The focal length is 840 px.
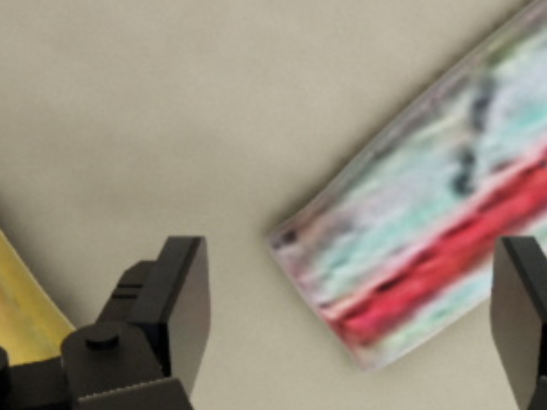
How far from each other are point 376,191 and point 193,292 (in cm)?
8.8

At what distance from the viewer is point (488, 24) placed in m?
0.220

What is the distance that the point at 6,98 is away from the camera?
9.47 inches

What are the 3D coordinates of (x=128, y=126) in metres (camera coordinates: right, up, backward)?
(-0.040, 0.022, -0.240)

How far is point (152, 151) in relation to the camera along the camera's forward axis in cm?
24.2

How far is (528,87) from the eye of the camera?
8.39 inches

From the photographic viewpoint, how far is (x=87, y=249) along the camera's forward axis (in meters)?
0.253

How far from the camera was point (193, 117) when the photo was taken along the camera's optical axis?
0.778 feet

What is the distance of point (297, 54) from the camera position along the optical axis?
0.749 feet

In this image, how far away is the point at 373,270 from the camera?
23.6 centimetres

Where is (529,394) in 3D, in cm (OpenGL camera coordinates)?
(4.2, -3.1, -13.6)

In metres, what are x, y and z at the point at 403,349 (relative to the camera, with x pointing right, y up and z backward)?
(0.038, -0.042, -0.246)

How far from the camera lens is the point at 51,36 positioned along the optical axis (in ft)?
0.766
